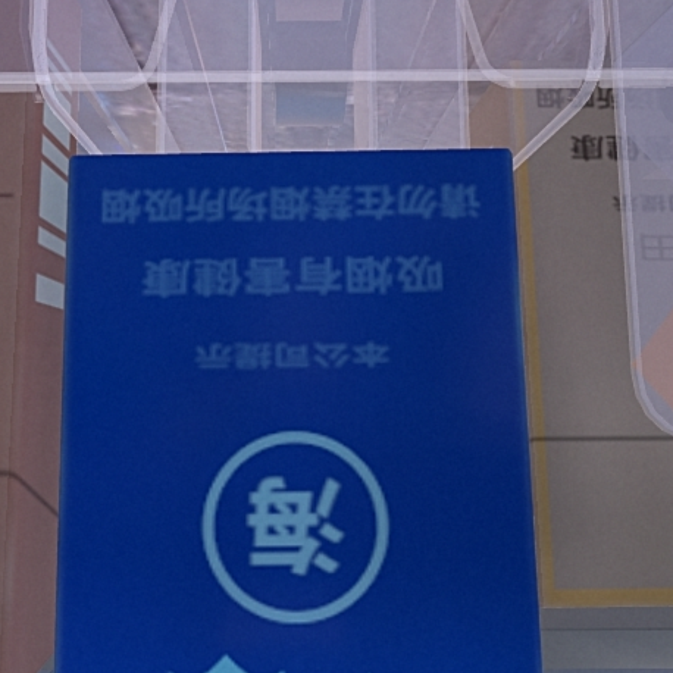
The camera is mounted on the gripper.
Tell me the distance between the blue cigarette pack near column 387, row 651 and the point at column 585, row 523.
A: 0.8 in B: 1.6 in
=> B
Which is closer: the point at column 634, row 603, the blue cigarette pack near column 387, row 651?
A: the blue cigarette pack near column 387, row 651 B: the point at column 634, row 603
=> A
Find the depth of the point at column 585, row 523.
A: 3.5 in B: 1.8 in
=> A
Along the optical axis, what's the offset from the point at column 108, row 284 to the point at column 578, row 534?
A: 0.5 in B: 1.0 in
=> B
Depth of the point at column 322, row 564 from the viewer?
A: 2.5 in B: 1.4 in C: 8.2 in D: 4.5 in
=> A
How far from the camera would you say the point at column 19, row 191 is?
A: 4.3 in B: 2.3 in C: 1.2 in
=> B
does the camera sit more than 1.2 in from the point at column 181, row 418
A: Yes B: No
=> A
